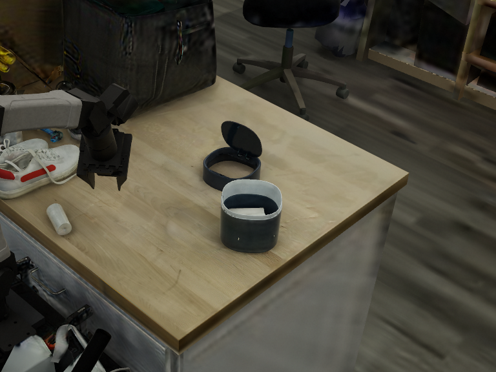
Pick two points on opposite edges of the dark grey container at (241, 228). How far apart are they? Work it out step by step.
Physical size ~ 13.0 cm
Edges: (219, 227), (278, 232)
Size in pixels = sqrt((278 - 219)**2 + (232 - 227)**2) = 59 px
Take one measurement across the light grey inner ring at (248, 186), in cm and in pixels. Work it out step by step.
Physical size ~ 13.6 cm
Edges: (220, 199), (282, 199)
Size in pixels = 282 - 220 = 62 px
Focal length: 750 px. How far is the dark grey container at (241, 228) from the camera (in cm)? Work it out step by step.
Distance from the camera = focal length * physical size / size in pixels = 750 * 13.0 / 59 = 165.3 cm
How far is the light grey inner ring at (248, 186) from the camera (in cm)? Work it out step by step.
Distance from the camera = focal length * physical size / size in pixels = 750 * 13.6 / 62 = 164.5 cm
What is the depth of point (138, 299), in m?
1.507
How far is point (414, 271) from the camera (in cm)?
291.8
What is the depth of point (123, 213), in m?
1.725
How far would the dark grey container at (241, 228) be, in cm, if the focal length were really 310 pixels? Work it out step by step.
Distance from the camera = focal length * physical size / size in pixels = 310 * 13.0 / 59 = 68.3 cm
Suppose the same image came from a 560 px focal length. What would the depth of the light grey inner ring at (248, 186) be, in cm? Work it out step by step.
Distance from the camera = focal length * physical size / size in pixels = 560 * 13.6 / 62 = 122.8 cm
